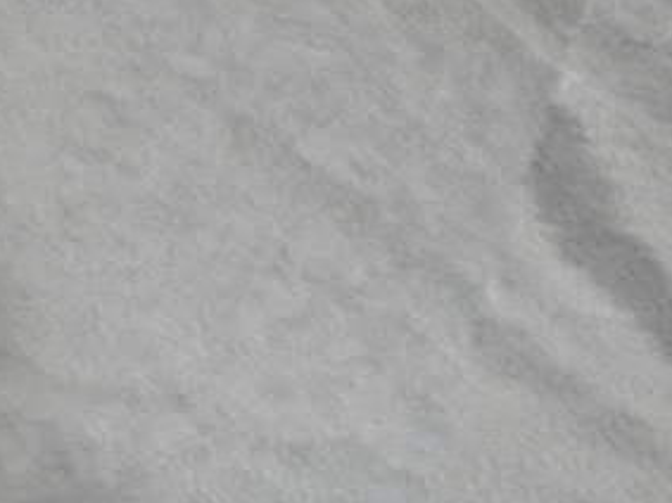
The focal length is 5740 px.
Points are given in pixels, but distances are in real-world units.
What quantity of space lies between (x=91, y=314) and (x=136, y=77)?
12.6 centimetres

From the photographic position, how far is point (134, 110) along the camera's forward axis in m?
1.63

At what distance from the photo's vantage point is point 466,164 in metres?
1.65

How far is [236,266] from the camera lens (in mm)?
1572

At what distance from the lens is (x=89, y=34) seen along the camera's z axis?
165.4 cm

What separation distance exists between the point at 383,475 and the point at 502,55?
23.0cm

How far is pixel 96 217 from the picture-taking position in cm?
157.4

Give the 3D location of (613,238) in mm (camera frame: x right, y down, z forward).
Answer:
(79, -4, 1634)

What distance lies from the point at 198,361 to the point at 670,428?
0.13 meters

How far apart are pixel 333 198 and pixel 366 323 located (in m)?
0.06

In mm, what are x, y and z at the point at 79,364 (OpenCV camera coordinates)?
(-68, 30, 1513)

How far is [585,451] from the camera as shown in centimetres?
154.1

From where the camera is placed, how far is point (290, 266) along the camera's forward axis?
1.58 m

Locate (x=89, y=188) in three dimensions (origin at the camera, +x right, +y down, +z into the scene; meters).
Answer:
(-0.068, -0.017, 1.585)

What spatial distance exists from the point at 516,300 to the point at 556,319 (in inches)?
0.49

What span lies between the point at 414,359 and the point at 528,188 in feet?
0.35

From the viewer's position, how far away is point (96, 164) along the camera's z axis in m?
1.60

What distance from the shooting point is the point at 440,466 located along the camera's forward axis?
151.7cm
